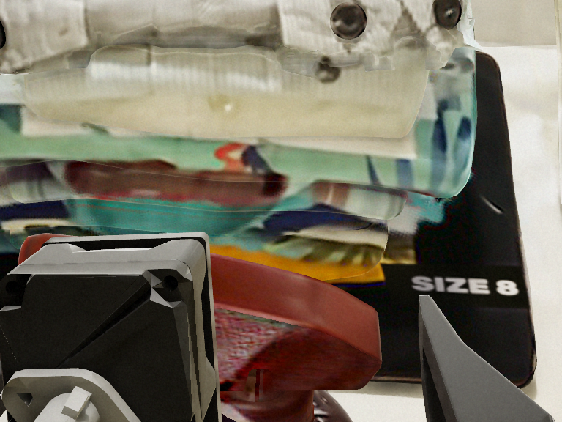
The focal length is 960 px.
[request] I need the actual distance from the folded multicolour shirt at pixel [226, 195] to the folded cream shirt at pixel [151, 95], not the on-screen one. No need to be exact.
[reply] 6 centimetres
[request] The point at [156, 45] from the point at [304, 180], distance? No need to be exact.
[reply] 8 centimetres
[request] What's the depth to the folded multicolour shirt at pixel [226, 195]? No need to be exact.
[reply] 41 centimetres
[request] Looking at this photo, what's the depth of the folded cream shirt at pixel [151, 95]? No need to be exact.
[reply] 38 centimetres
